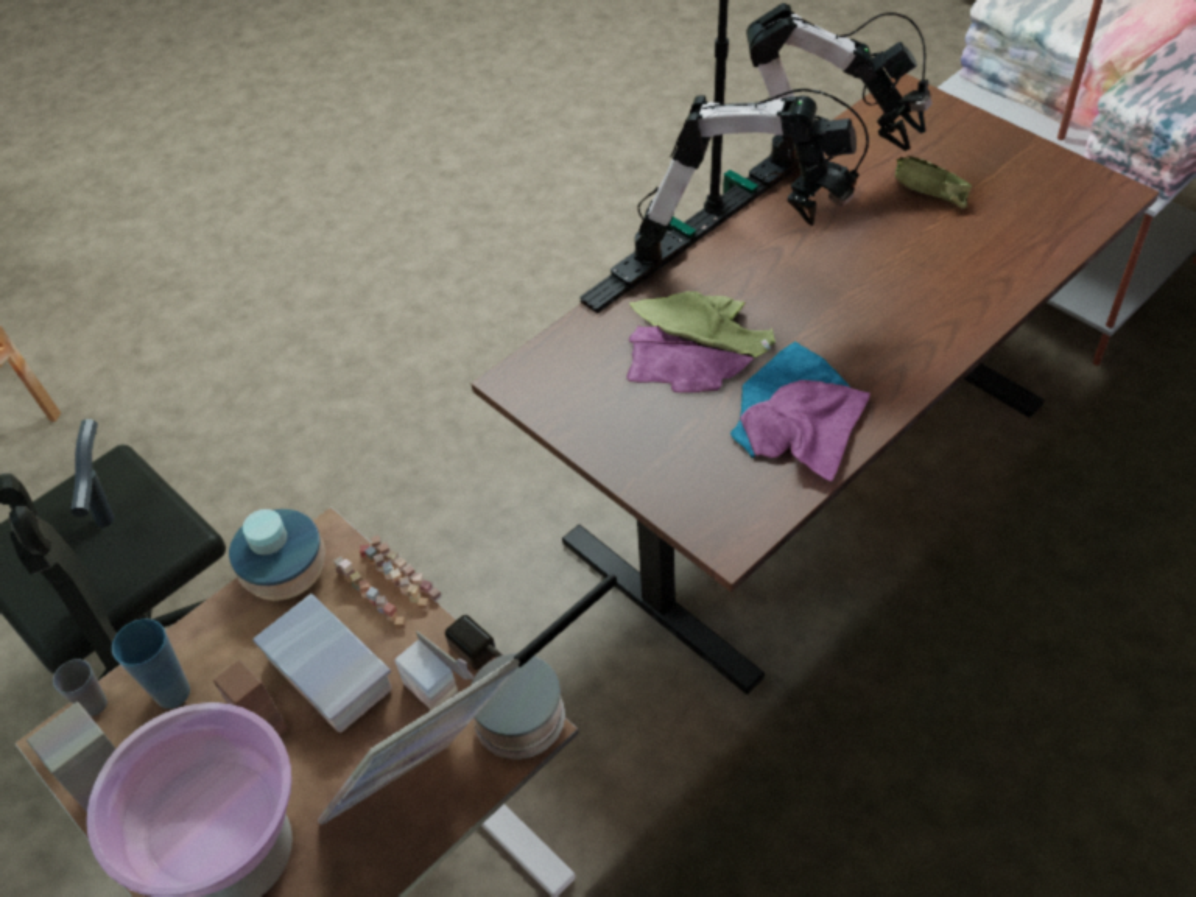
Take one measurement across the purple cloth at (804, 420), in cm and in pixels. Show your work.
Actual size ≈ 20.9 cm
Opposite edges: (757, 404), (848, 436)
Size in the image = √((848 - 757)² + (436 - 404)²) = 96 px
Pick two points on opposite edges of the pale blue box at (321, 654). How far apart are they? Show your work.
Actual size ≈ 14.3 cm
Opposite edges: (292, 683), (348, 629)
Size in the image = √((348 - 292)² + (683 - 629)²) = 78 px
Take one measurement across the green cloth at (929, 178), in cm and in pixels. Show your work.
Actual size ≈ 19.4 cm
Opposite edges: (897, 166), (968, 193)
Size in the image = √((968 - 897)² + (193 - 166)²) = 76 px
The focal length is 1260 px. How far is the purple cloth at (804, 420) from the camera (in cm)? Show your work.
Depth = focal length × actual size / size in the image = 1260 × 20.9 / 96 = 274.3 cm
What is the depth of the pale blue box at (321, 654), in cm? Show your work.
Depth = focal length × actual size / size in the image = 1260 × 14.3 / 78 = 231.0 cm
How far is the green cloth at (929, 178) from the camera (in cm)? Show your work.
Depth = focal length × actual size / size in the image = 1260 × 19.4 / 76 = 321.6 cm
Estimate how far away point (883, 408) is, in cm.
276.3
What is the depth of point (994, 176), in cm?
323.0
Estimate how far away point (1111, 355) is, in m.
3.80
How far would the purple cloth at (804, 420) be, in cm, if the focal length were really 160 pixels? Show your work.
Depth = focal length × actual size / size in the image = 160 × 20.9 / 96 = 34.8 cm
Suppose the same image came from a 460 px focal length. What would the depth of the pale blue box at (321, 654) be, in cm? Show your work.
Depth = focal length × actual size / size in the image = 460 × 14.3 / 78 = 84.3 cm
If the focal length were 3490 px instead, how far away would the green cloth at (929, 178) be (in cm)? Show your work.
Depth = focal length × actual size / size in the image = 3490 × 19.4 / 76 = 890.9 cm
